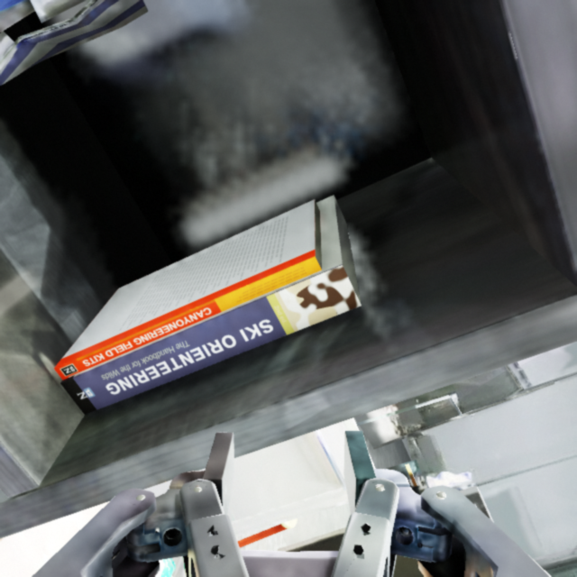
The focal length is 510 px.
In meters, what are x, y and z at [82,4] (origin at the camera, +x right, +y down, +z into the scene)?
(-0.215, -0.297, 0.535)

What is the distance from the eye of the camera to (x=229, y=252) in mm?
435

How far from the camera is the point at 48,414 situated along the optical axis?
360mm

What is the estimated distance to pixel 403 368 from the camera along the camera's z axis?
275mm

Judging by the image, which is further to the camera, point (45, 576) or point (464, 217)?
point (464, 217)

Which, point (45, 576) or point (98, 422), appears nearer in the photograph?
point (45, 576)

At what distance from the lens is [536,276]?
28.2 centimetres

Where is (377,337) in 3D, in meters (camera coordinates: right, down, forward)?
(0.052, 0.029, 0.301)

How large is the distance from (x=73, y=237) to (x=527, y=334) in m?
0.389

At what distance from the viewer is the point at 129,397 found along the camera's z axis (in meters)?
0.384

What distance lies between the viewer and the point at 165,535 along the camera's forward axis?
0.545 feet

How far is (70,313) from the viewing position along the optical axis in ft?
1.397

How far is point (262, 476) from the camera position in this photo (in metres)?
1.989

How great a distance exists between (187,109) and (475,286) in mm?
403

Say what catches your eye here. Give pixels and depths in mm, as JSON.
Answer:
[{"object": "ski orienteering book", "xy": [296, 297], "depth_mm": 342}]

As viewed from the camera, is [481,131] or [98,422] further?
[98,422]

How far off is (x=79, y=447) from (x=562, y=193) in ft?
1.080

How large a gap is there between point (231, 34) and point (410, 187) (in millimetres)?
248
